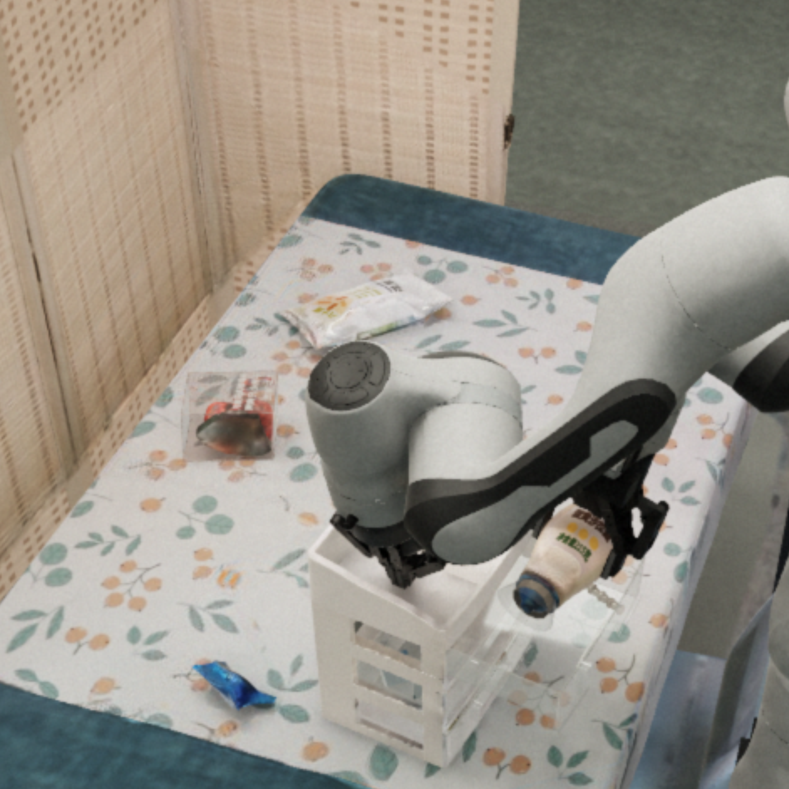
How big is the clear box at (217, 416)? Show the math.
Physical span ≈ 11.5 cm
Opposite edges: (181, 417), (277, 415)
Span in pixels = √((277 − 181)² + (417 − 415)²) = 96 px
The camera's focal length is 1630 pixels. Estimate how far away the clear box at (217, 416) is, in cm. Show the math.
Distance = focal length × physical span / span in pixels = 1630 × 11.5 / 96 = 195.3 cm
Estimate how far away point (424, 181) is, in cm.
252.3
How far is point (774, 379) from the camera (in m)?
1.435
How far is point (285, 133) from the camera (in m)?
2.519
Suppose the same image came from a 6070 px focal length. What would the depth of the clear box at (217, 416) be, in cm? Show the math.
Distance = focal length × physical span / span in pixels = 6070 × 11.5 / 96 = 727.1 cm
